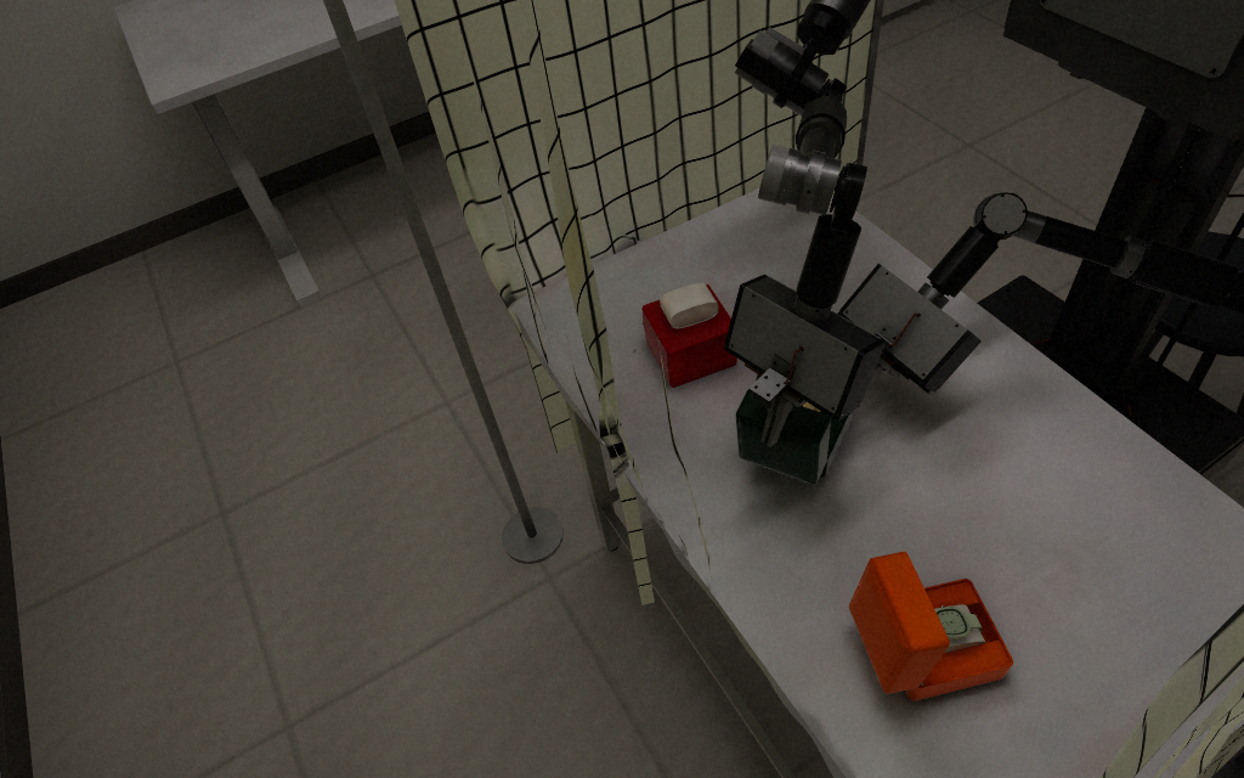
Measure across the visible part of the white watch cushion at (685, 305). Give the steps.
True size ≈ 6.9 cm
Endpoints: (664, 313), (712, 297)
Apparent size = √((712 - 664)² + (313 - 297)²) = 51 px
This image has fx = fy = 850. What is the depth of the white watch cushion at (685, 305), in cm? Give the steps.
Distance from the camera = focal length × true size / apparent size = 850 × 6.9 / 51 = 115.0 cm
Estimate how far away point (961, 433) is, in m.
1.11
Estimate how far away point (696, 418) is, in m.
1.17
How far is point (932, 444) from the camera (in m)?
1.10
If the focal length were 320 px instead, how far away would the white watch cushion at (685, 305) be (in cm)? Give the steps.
Distance from the camera = focal length × true size / apparent size = 320 × 6.9 / 51 = 43.3 cm
